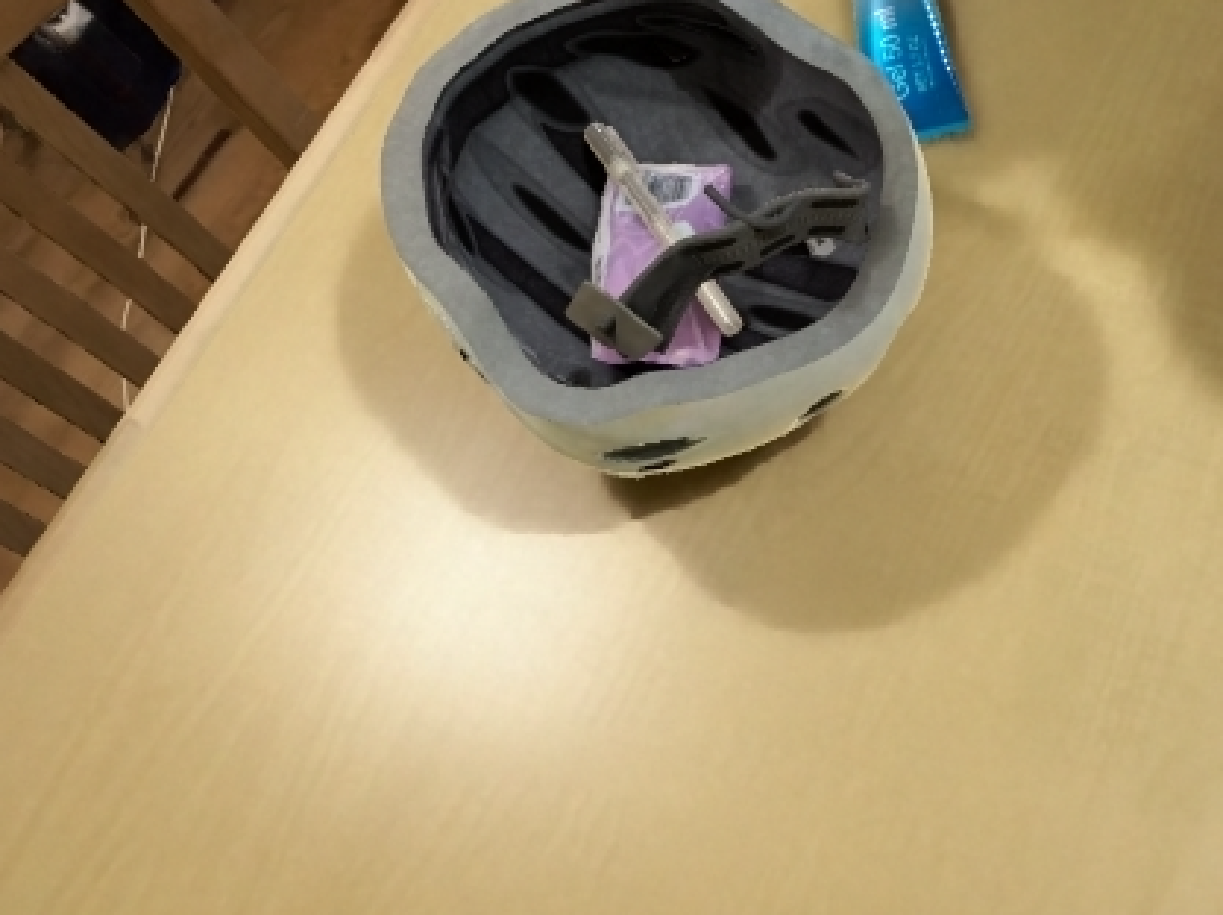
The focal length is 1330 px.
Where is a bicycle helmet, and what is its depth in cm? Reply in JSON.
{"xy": [517, 306], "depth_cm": 61.9}
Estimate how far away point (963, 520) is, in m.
0.582
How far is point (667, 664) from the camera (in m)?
0.580
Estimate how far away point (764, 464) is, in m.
0.615
